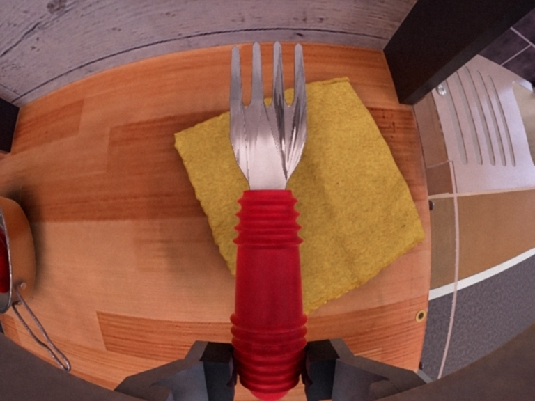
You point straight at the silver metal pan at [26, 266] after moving 18.3 cm left and 1.2 cm up.
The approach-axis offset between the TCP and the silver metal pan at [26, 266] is 3.2 cm.
